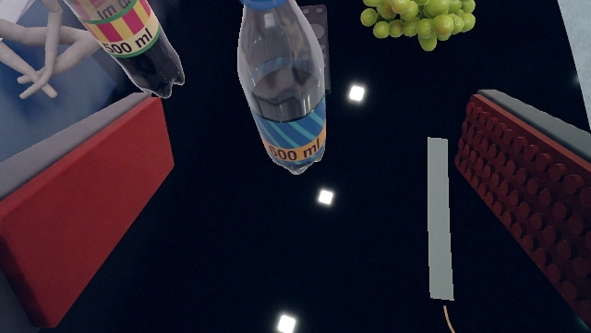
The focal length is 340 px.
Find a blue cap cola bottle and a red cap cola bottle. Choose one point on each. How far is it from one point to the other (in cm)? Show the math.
Blue cap cola bottle: at (292, 88), depth ≈ 22.9 cm
Red cap cola bottle: at (156, 57), depth ≈ 37.0 cm
Difference across the image ≈ 16.2 cm
Depth difference = 37.0 − 22.9 = 14.1 cm
Total distance = √(difference across the image² + depth difference²) = √(16.2² + 14.1²) = 21.5 cm
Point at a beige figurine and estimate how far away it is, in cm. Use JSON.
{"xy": [79, 39], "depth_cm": 45.0}
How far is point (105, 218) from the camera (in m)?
0.068
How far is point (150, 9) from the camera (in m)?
0.344
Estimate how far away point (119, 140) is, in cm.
7.3
